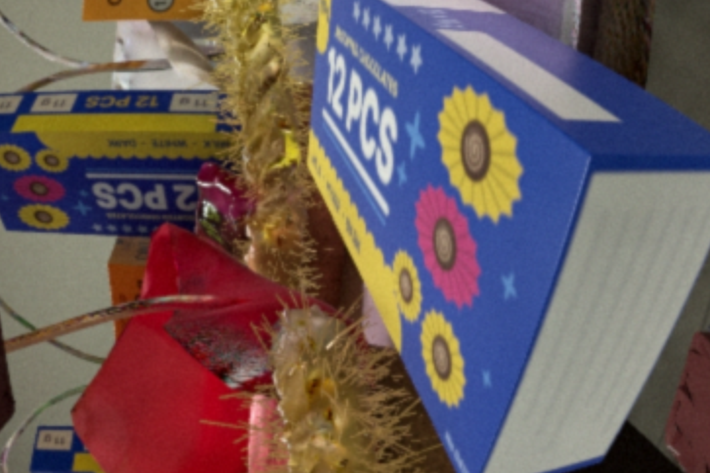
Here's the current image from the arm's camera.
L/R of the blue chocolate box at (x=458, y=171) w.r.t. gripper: Right.
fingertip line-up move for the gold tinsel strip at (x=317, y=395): Left by 0.4 in, down by 2.9 in.
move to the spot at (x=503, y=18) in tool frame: Right by 1.8 in, up by 2.0 in, forward by 5.1 in.
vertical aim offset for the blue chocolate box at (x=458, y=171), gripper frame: Up by 0.4 in.
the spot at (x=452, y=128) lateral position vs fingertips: Right by 1.0 in.
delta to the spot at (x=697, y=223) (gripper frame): Right by 2.8 in, up by 0.3 in, forward by 1.8 in.
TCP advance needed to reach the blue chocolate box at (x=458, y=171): 3.1 in.
